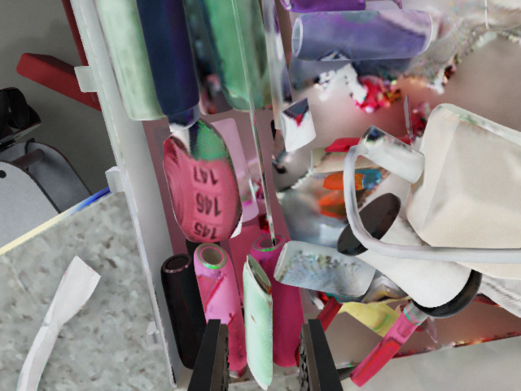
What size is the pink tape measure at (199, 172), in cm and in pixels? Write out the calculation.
True size ≈ 4.2 cm
Endpoints: (189, 128), (216, 241)
Size in the image = √((216 - 189)² + (241 - 128)²) = 116 px
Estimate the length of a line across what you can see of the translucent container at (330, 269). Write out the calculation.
True size ≈ 3.6 cm
Endpoints: (278, 259), (371, 278)
Size in the image = √((371 - 278)² + (278 - 259)²) = 95 px
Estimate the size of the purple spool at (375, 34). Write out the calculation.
True size ≈ 4.5 cm
Endpoints: (292, 37), (432, 32)
Size in the image = √((432 - 292)² + (37 - 32)²) = 140 px
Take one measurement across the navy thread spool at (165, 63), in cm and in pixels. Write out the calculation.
True size ≈ 1.5 cm
Endpoints: (149, 67), (192, 59)
Size in the image = √((192 - 149)² + (67 - 59)²) = 44 px
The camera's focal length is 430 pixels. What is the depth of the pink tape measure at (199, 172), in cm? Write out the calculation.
Depth = focal length × true size / size in the image = 430 × 4.2 / 116 = 15.6 cm
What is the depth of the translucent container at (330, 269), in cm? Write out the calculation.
Depth = focal length × true size / size in the image = 430 × 3.6 / 95 = 16.3 cm
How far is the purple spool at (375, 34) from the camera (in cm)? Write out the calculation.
Depth = focal length × true size / size in the image = 430 × 4.5 / 140 = 13.8 cm
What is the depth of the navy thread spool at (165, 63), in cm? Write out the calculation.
Depth = focal length × true size / size in the image = 430 × 1.5 / 44 = 14.7 cm
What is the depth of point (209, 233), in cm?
15.7
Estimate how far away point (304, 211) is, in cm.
17.2
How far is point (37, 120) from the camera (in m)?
0.821
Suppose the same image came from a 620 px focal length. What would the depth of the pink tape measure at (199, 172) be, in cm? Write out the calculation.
Depth = focal length × true size / size in the image = 620 × 4.2 / 116 = 22.4 cm
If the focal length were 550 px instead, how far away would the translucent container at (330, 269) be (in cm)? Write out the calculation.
Depth = focal length × true size / size in the image = 550 × 3.6 / 95 = 20.8 cm
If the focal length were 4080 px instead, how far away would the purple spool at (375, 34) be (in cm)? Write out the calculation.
Depth = focal length × true size / size in the image = 4080 × 4.5 / 140 = 131.1 cm
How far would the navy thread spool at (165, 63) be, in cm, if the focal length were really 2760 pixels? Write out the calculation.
Depth = focal length × true size / size in the image = 2760 × 1.5 / 44 = 94.1 cm
